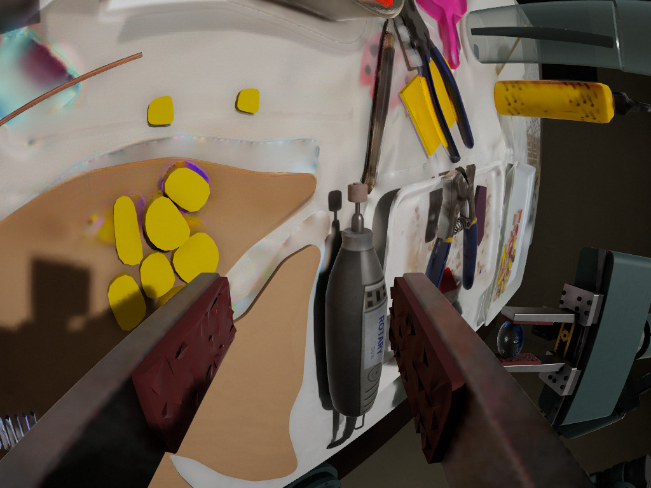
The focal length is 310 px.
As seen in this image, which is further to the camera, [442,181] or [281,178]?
[442,181]

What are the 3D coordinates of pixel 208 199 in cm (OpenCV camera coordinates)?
(-6.1, -2.4, 15.6)

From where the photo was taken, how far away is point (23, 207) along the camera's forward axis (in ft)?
0.303

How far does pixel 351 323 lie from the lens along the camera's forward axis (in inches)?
8.11

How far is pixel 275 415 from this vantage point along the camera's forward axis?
0.734 feet

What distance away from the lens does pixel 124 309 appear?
0.429 ft

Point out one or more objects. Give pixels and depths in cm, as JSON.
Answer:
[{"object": "blue-handled pliers", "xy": [413, 46], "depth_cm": 22.2}, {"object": "blue-handled tile nippers", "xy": [456, 180], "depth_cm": 27.2}, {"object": "yellow squeeze bottle", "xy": [517, 94], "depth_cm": 35.2}]

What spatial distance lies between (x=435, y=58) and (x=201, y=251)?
267mm

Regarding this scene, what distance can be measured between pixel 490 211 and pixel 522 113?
0.158 meters

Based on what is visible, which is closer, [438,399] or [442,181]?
[438,399]

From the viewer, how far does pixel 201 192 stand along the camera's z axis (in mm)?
148

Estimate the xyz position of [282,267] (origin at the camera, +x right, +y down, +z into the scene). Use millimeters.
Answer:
(-27, 15, 198)

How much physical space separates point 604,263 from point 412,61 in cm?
22.9

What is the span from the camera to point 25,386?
98mm

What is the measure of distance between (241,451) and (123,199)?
20.7 centimetres

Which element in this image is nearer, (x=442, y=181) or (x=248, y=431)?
(x=248, y=431)

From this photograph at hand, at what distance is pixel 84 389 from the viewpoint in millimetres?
28

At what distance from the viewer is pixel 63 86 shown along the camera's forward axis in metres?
0.093
